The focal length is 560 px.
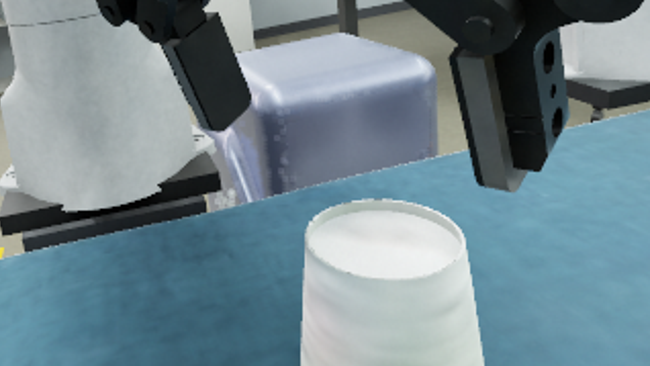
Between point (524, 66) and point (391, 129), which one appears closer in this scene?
point (524, 66)

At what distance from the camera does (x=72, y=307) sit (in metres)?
0.309

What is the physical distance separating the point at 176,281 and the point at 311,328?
0.137 m

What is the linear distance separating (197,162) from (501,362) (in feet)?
0.828

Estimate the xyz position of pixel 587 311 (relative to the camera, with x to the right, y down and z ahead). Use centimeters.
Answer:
(11.0, 5.5, 31.7)

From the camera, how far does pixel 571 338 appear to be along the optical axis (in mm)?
301

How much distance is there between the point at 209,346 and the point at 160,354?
0.080 ft

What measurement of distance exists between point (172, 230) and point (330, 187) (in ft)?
0.396

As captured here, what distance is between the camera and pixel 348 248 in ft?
0.732

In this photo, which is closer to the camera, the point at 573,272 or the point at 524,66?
the point at 524,66

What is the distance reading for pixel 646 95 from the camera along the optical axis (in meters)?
0.556

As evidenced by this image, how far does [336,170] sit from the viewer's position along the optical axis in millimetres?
619

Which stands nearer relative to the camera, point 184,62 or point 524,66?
point 524,66

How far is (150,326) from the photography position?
0.298 m

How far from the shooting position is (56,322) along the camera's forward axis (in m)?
0.298

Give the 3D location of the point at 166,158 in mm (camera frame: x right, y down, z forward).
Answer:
(-125, -17, 423)

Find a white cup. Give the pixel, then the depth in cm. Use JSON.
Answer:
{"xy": [405, 301], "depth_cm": 20.1}

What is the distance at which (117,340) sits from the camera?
28.8 cm
